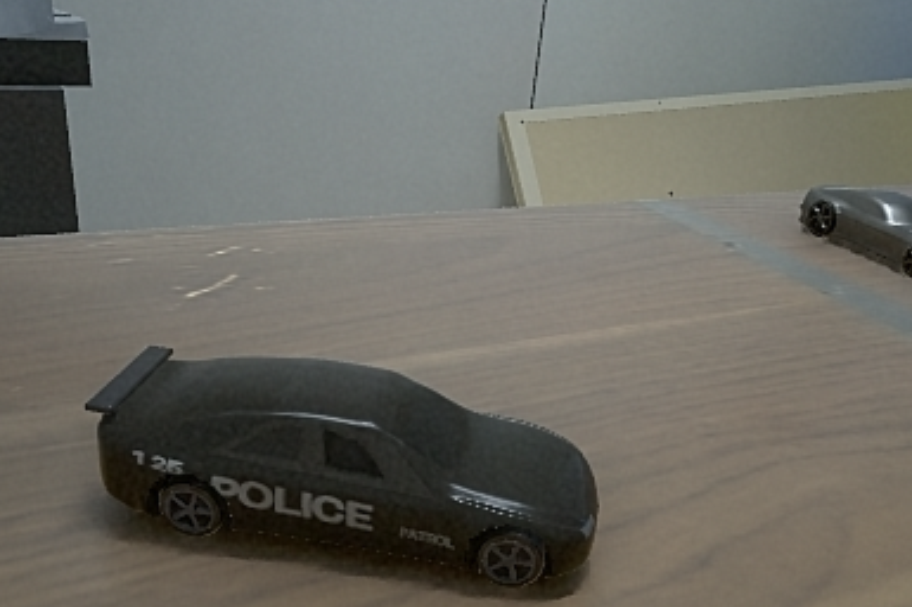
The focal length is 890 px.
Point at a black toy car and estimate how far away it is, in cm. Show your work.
Location: (361, 458)
Opposite edges: (99, 421), (599, 502)
Apparent size = √((599 − 99)² + (502 − 421)²) = 507 px
True size ≈ 8.2 cm
Distance = focal length × true size ÷ apparent size = 890 × 8.2 ÷ 507 = 14.4 cm
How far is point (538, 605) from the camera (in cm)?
14.1
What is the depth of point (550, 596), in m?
0.143
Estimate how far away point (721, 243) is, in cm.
32.5
